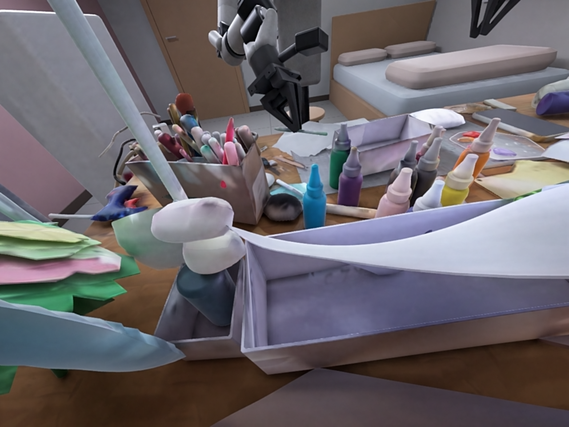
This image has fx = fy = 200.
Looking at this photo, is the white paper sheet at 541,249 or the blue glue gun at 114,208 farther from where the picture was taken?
blue glue gun
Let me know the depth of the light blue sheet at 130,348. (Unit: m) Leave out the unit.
0.103
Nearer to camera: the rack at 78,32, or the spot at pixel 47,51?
rack at 78,32
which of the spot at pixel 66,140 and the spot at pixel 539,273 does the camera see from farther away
spot at pixel 66,140
